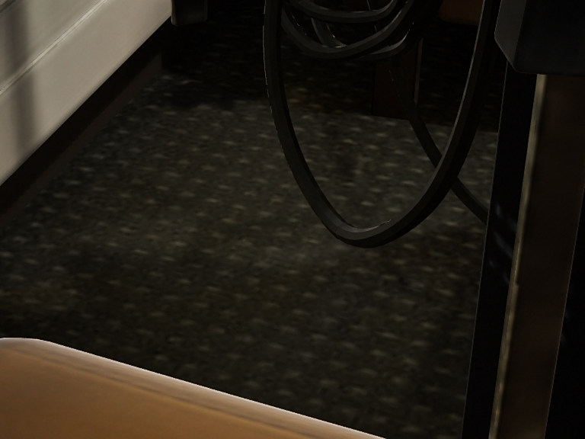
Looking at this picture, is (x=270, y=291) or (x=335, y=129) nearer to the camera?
(x=270, y=291)

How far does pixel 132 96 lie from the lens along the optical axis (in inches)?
63.21

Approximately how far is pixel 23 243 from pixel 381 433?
1.331ft

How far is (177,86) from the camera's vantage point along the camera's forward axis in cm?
163.0

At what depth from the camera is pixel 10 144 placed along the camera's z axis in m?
1.133

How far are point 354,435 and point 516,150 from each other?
1.336ft

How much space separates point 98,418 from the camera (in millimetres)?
154

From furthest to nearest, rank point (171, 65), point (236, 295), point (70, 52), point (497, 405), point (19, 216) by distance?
point (171, 65) → point (19, 216) → point (236, 295) → point (70, 52) → point (497, 405)

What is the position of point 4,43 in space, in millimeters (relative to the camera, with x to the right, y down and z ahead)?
(-212, -130, 1090)

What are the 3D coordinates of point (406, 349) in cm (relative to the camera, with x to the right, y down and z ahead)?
(9.8, 11.2, 127.4)

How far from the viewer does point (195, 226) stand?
1.413 m

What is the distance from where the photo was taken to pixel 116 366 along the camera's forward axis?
17.0 centimetres

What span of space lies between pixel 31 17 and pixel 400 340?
0.421 metres

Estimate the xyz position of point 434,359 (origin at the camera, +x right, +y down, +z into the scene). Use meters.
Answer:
(0.121, 0.119, 1.264)

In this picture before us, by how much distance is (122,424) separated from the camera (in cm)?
15.3

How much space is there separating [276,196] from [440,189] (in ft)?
3.399

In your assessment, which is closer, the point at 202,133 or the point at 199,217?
the point at 199,217

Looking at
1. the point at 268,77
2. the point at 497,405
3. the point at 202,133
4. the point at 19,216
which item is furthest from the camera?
the point at 202,133

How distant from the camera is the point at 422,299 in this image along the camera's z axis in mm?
1331

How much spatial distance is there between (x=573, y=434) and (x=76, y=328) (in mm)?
777

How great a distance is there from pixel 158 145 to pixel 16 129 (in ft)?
1.309

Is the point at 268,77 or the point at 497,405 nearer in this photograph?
the point at 497,405

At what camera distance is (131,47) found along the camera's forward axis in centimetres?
130.3
